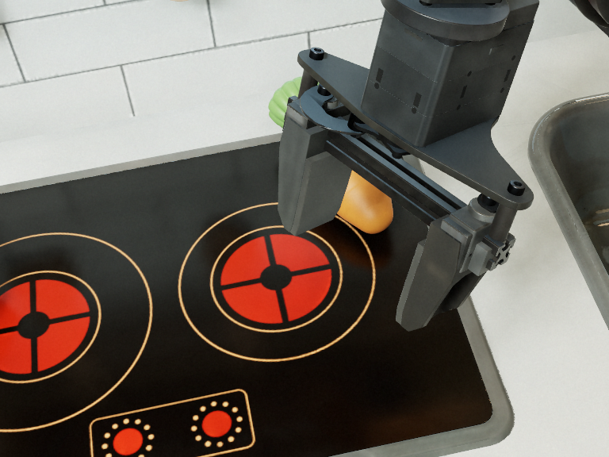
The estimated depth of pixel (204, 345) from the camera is 0.441 meters.
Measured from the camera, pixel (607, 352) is 0.429 meters away.
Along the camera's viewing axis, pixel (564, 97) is 0.529 meters out.
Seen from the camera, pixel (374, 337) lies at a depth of 0.438 meters.
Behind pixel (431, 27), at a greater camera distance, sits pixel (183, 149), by 0.234 meters.
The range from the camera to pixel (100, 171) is 0.514 meters.
